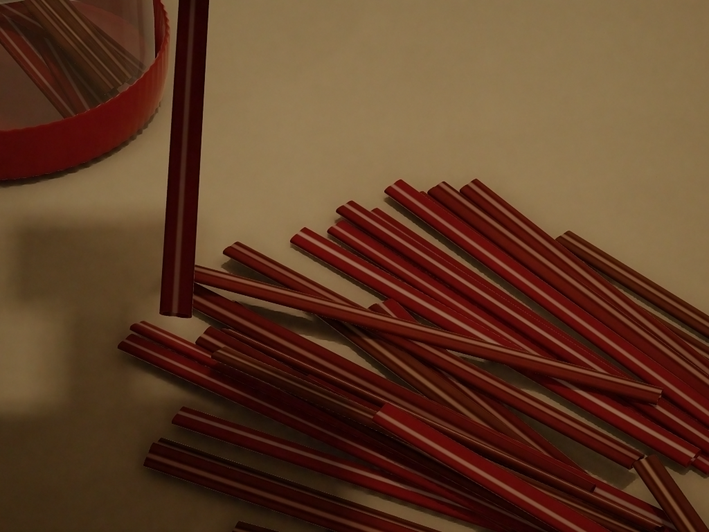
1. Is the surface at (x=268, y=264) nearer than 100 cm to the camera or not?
Yes
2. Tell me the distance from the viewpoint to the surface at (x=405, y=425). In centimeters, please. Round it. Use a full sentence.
In camera coordinates, the surface at (x=405, y=425) has a depth of 60 cm.
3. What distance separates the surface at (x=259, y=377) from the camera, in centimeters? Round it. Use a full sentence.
Looking through the camera, the surface at (x=259, y=377) is about 61 cm away.
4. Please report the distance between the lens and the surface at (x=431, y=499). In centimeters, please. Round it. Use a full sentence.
The photo places the surface at (x=431, y=499) at a depth of 59 cm.
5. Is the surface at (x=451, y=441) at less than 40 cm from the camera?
No
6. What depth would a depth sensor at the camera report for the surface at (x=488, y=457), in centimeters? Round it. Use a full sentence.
The camera sees the surface at (x=488, y=457) at a depth of 60 cm.
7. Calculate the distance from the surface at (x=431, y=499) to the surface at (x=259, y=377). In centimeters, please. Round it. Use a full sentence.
In the real scene, the surface at (x=431, y=499) and the surface at (x=259, y=377) are separated by 5 cm, point to point.
